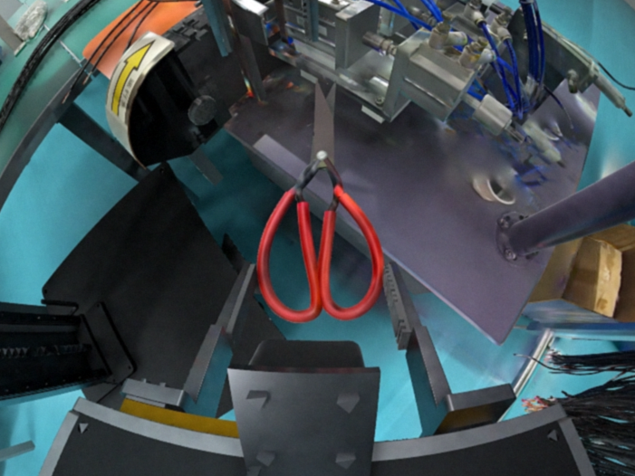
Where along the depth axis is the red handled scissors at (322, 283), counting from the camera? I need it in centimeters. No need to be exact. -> 16 cm.
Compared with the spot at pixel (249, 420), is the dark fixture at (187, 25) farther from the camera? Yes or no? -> Yes.
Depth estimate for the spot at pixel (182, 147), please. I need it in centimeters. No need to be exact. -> 30 cm.
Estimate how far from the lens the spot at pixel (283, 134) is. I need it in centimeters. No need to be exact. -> 33 cm.
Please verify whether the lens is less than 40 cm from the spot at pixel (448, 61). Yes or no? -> Yes.
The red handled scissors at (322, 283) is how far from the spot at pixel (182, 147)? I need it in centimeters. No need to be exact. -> 25 cm.
